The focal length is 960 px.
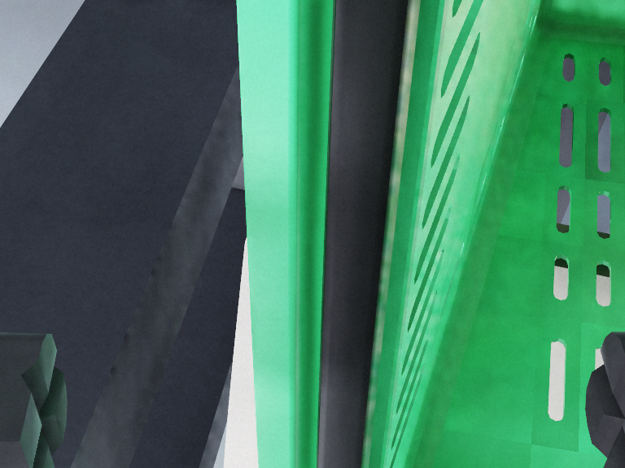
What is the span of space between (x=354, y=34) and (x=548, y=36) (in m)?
0.254

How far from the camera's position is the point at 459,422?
249 millimetres

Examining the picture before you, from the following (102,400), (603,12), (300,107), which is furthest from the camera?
(102,400)

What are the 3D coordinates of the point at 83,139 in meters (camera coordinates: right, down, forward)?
(-0.159, -0.066, 0.659)

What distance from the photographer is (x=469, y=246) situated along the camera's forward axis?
0.899 feet

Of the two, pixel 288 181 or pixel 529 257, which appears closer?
pixel 288 181

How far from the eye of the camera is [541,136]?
0.306 meters

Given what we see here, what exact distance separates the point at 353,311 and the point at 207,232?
0.647m

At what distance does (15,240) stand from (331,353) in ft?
1.610

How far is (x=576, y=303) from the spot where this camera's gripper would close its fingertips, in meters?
0.164

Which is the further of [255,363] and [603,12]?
[603,12]

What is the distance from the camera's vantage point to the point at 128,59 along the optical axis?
72.8 centimetres

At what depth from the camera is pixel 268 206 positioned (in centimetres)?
11.1

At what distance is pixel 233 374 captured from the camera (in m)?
0.376

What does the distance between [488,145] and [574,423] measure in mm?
75

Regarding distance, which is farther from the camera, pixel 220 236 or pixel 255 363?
pixel 220 236

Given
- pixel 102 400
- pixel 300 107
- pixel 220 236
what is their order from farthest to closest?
pixel 220 236, pixel 102 400, pixel 300 107

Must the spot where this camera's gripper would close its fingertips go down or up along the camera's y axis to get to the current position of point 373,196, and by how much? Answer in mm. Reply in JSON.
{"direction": "up", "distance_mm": 20}

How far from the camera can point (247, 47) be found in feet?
0.315

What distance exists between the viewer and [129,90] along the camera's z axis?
702 millimetres

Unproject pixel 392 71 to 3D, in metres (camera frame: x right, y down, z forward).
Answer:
(0.008, -0.017, 0.098)

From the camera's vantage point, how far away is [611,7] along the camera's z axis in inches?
12.78

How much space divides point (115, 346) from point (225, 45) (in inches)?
12.02

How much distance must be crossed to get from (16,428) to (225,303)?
1.121 meters

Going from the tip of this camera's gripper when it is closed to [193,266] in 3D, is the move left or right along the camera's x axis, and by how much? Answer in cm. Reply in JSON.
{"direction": "left", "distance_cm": 9.3}

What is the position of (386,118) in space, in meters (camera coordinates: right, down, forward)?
(0.008, -0.012, 0.103)

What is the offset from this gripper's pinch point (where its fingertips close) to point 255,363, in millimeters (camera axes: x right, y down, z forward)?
(-10, 3, 12)
